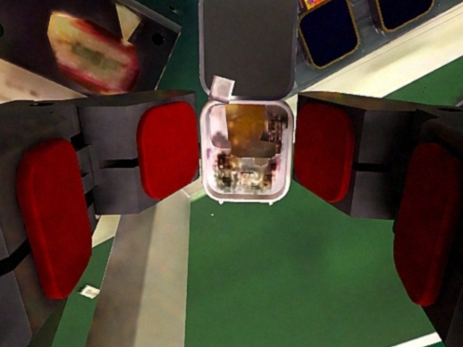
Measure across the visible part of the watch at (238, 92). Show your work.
Actual size ≈ 3.1 cm
Endpoints: (205, 92), (289, 92)
Size in pixels = 289 - 205 = 84 px
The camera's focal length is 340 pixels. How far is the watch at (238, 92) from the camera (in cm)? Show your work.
Distance = focal length × actual size / size in pixels = 340 × 3.1 / 84 = 12.5 cm
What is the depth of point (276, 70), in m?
0.125
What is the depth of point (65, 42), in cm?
14.7
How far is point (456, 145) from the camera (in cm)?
6.0
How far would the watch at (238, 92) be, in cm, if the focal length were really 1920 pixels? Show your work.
Distance = focal length × actual size / size in pixels = 1920 × 3.1 / 84 = 70.9 cm
